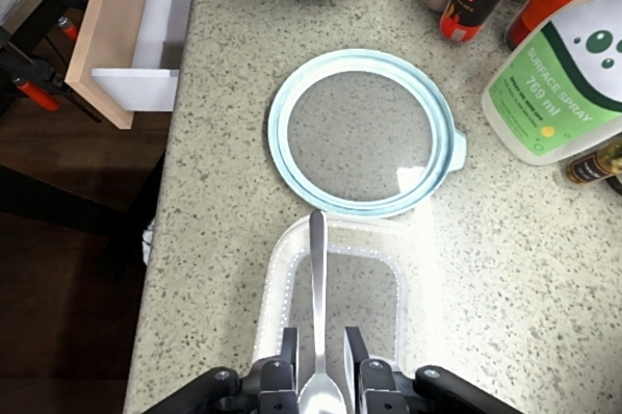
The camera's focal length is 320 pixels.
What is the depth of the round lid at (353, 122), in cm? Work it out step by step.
True size ≈ 19.2 cm
Endpoints: (311, 59), (410, 208)
Size in the image = sqrt((410 - 311)^2 + (208 - 59)^2) = 179 px
Depth = focal length * true size / size in the image = 320 * 19.2 / 179 = 34.3 cm
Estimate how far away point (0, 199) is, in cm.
60.3
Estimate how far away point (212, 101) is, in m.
0.352
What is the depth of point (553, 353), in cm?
27.3
